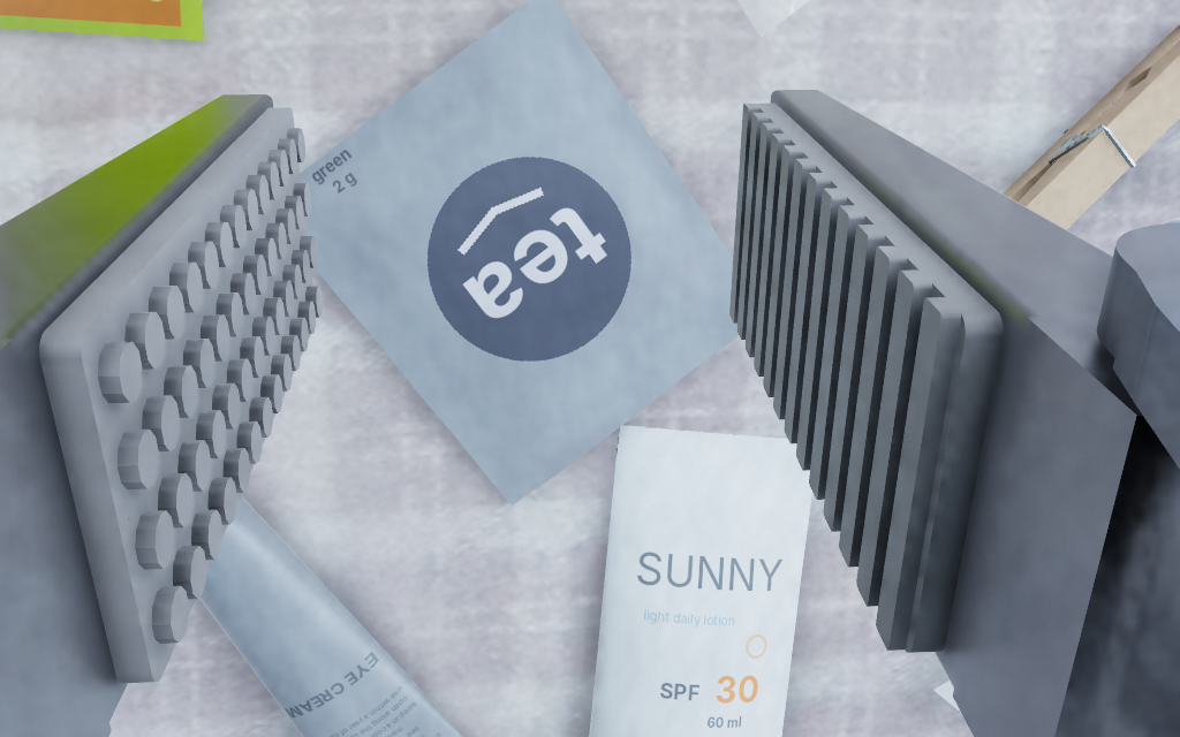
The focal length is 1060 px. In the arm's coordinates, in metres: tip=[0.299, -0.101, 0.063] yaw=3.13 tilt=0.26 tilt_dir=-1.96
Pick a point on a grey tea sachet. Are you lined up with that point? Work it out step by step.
Grey tea sachet: at (572, 243)
Spot straight below the gripper: (473, 185)
Error right in the picture ≈ 0.019 m
Error up in the picture ≈ -0.011 m
Picture right, in the arm's axes = (cos(yaw), sin(yaw)) = (cos(3.13), sin(3.13)) = (-1.000, 0.012)
Picture up, in the arm's axes = (-sin(yaw), cos(yaw)) = (-0.012, -1.000)
Move = error right × picture right + error up × picture up = 0.019 × (-1.000, 0.012) + (-0.011) × (-0.012, -1.000) = (-0.019, 0.011) m
Goal = tip + move = (0.299, -0.101) + (-0.019, 0.011) = (0.280, -0.090) m
Distance to move = √((-0.019)² + 0.011²) = 0.022 m
Lined up (within 0.02 m)? 0.022 ≥ 0.02, so no
